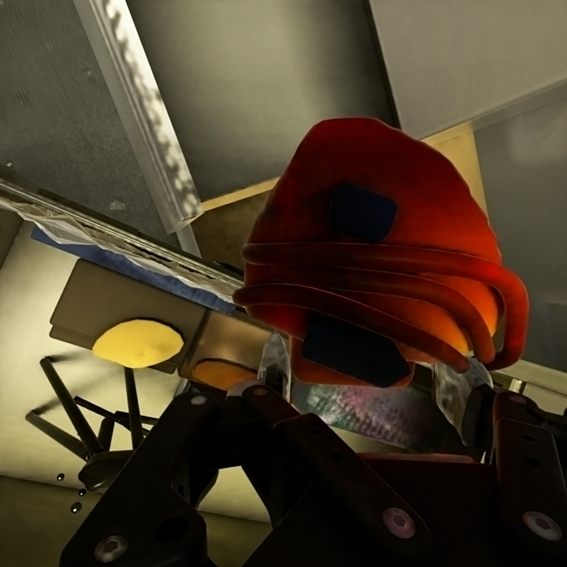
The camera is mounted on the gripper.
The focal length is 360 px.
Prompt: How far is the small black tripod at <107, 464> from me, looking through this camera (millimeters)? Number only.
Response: 251

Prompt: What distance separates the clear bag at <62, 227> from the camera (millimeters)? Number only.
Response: 237

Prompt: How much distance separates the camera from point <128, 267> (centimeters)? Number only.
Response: 30.8

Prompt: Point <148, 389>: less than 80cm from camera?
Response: yes

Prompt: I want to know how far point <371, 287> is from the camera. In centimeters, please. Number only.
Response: 10.1

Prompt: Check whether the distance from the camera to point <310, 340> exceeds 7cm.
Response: yes

